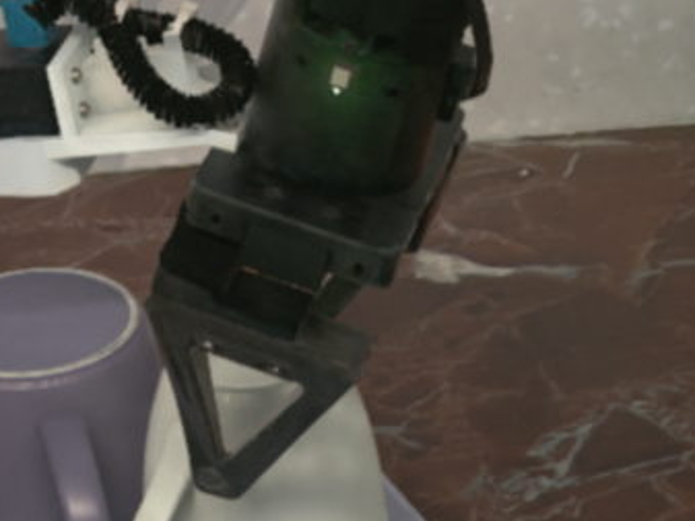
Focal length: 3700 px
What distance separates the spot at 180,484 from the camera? Approximately 116.2 cm
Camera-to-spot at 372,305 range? Approximately 140.7 cm
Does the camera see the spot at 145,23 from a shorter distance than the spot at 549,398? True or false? True
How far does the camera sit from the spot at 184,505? Approximately 117.2 cm
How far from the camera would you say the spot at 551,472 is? Approximately 129.8 cm
